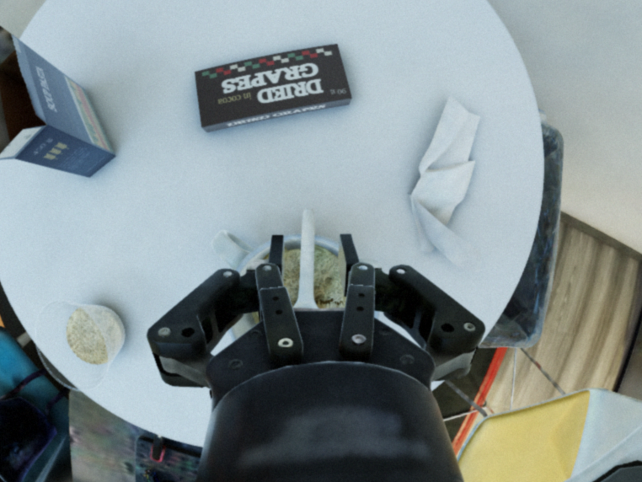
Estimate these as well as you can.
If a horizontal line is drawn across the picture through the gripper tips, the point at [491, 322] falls below it.
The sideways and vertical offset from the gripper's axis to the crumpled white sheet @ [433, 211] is 13 centimetres to the right and 3 centimetres down.
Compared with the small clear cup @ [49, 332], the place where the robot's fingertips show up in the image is higher.
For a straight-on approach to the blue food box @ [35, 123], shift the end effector 28 centimetres to the left and 8 centimetres up.
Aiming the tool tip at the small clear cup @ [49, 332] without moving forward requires 27 centimetres to the left and 13 centimetres down.
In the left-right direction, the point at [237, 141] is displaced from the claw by 7 centimetres to the left.
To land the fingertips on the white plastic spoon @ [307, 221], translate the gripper 0 centimetres to the left, 0 centimetres up and 4 centimetres forward.
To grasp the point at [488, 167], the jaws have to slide right.
